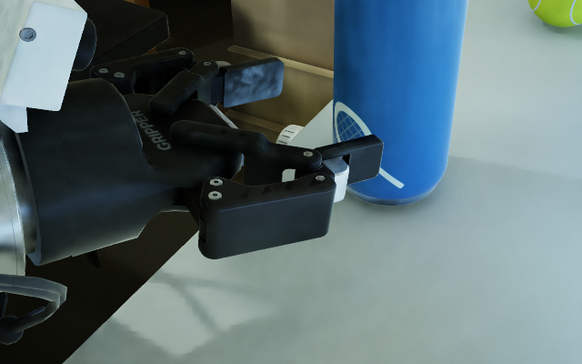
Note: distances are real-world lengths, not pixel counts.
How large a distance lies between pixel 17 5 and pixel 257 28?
117.0cm

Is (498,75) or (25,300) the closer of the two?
(498,75)

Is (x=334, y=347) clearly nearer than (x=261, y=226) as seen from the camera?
No

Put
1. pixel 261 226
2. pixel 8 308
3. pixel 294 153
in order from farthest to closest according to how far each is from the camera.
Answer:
pixel 8 308 > pixel 294 153 > pixel 261 226

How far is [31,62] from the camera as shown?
0.25 m

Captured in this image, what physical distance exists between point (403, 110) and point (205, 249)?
0.525ft

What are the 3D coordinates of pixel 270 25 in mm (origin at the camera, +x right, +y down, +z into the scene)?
(-36, -279, 1374)

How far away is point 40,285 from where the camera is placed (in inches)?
11.61

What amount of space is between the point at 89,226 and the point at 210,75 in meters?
0.12

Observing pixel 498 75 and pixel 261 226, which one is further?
pixel 498 75

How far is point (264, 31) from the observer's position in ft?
4.56

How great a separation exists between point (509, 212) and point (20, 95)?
314mm

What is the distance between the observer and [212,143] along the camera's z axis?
34.3 centimetres

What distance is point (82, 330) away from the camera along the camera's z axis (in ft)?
4.71

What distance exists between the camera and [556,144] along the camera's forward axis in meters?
0.52

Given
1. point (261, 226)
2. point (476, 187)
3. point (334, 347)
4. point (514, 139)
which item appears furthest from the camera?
point (514, 139)

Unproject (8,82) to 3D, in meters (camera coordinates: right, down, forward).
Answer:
(-0.090, -0.032, 0.245)

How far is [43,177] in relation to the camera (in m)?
0.30

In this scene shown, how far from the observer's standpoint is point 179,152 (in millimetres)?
341

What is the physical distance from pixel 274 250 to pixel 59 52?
0.738ft

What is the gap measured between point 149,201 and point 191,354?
0.10 meters

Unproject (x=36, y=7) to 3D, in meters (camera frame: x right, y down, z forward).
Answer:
(-0.078, -0.054, 0.238)

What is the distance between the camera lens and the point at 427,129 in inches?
17.24
